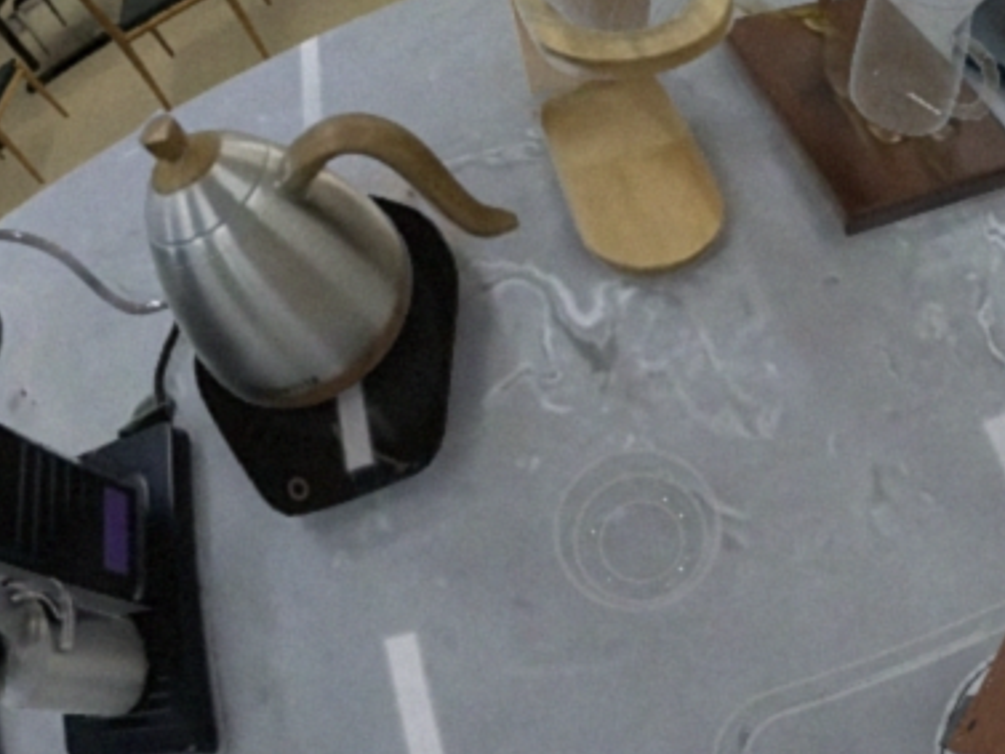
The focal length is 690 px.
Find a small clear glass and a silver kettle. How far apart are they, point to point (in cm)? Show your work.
Small clear glass: at (643, 520), depth ~ 36.1 cm
Silver kettle: at (281, 337), depth ~ 34.7 cm
Offset in the image plane ~ 21.5 cm
Depth offset = 36.1 - 34.7 = 1.4 cm
Distance = sqrt(offset in the image plane**2 + depth offset**2) = sqrt(21.5**2 + 1.4**2) = 21.5 cm
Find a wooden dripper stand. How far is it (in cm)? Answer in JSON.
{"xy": [641, 203], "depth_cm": 44.0}
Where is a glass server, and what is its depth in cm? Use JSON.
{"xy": [897, 86], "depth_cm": 37.3}
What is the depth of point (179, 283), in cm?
32.3
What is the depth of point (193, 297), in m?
0.33
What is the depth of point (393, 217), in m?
0.46
